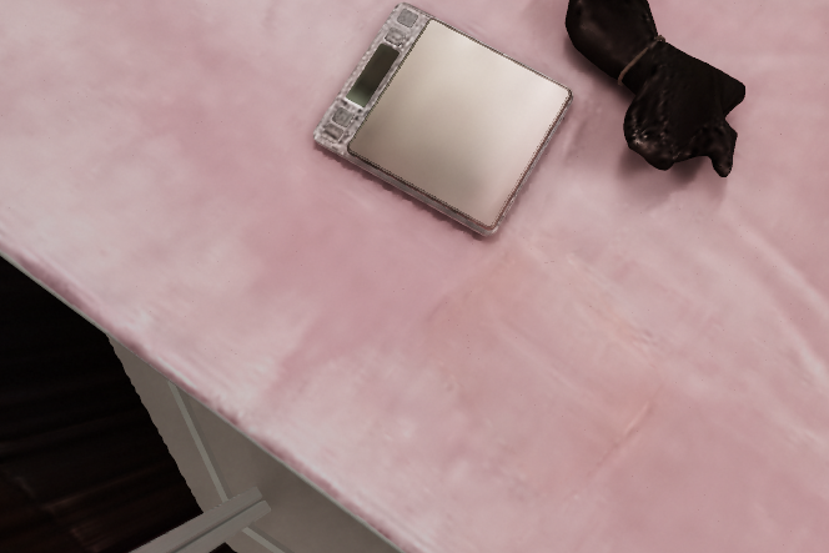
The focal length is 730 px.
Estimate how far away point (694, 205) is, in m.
0.443
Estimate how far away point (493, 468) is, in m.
0.413
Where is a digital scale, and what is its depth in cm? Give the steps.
Location: (440, 150)
Endpoints: (356, 67), (534, 166)
Span in pixels = sqrt((534 - 356)^2 + (166 - 67)^2) = 204 px
True span ≈ 12.7 cm
Depth = focal length * true span / span in pixels = 730 * 12.7 / 204 = 45.4 cm
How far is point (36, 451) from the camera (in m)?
0.761
